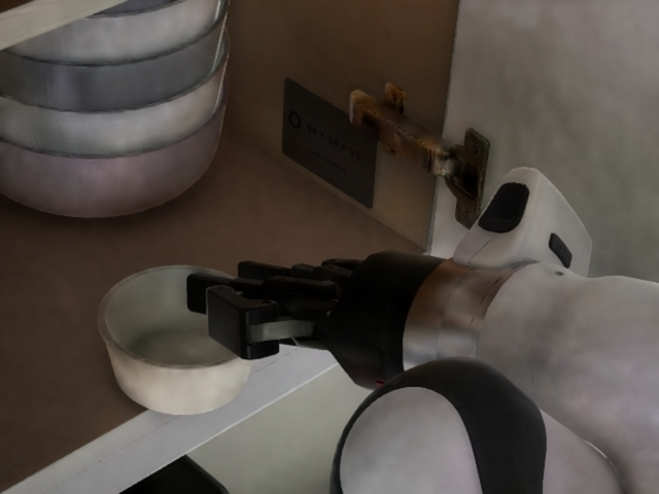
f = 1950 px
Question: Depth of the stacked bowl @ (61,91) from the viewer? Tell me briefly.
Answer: The range from the camera to the stacked bowl @ (61,91) is 113.3 centimeters.

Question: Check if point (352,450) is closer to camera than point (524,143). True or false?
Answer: true

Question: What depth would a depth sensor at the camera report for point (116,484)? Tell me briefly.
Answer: The distance from the camera to point (116,484) is 108.3 centimeters.

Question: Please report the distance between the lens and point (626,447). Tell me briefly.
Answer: The range from the camera to point (626,447) is 85.9 centimeters.

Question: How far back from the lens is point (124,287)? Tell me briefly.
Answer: Point (124,287) sits 109.2 centimeters from the camera.

